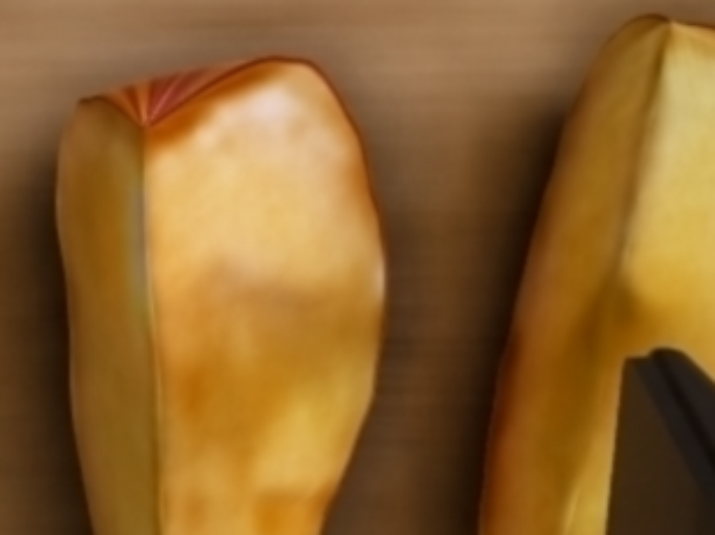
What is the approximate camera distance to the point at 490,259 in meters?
0.15

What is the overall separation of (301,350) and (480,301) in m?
0.02

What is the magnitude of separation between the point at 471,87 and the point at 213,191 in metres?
0.03

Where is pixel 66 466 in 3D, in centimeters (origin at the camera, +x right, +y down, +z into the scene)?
(-2.7, 1.8, 15.3)

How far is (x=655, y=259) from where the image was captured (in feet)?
0.43

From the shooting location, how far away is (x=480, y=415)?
153 mm

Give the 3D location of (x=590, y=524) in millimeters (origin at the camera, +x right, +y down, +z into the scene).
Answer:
(19, 21, 136)

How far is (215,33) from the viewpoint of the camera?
14.0 centimetres

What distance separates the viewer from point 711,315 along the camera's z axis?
5.35 inches

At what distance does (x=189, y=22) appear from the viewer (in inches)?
5.49

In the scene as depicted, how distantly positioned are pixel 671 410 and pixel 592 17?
69 mm

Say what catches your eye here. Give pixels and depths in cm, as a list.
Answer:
- apple slice (257,377): 13.7 cm

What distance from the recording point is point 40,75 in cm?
14.0

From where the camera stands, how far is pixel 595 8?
0.462 feet
